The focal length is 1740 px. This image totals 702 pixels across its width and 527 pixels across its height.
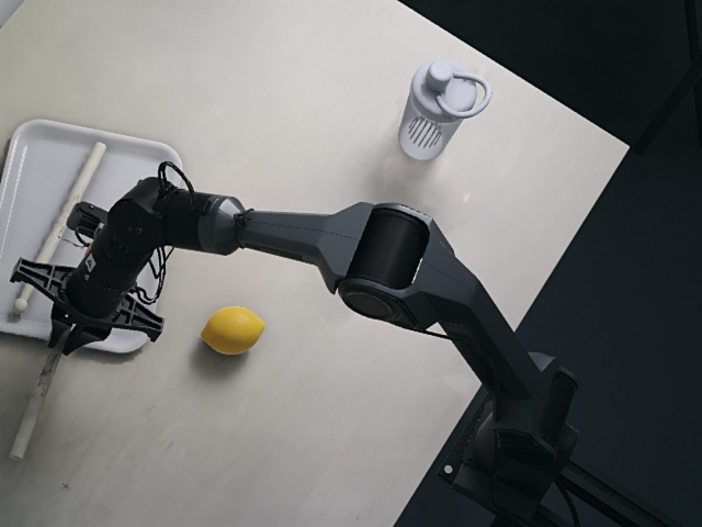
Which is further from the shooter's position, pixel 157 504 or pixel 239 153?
pixel 239 153

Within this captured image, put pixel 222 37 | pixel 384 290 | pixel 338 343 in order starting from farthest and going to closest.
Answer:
pixel 222 37, pixel 338 343, pixel 384 290

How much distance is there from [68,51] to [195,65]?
0.150m

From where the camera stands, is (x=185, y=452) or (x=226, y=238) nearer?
(x=226, y=238)

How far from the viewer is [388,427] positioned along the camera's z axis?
1.928 m

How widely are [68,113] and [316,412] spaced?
0.452m

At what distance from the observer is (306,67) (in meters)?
2.088

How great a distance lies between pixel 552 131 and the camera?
2.111m

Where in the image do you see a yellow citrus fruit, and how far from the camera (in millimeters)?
(238, 321), 1891 millimeters

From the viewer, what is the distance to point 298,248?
63.05 inches

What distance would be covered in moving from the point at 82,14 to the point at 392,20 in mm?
375

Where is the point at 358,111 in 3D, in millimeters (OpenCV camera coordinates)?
(9, -181, 2076)

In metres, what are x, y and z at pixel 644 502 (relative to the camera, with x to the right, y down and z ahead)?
(0.325, 0.264, 1.929)

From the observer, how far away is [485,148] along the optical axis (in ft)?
6.844

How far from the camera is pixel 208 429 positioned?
1892mm

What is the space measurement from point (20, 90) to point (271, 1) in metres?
0.326

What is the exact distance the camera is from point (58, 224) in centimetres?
193.2

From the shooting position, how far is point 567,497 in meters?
1.880
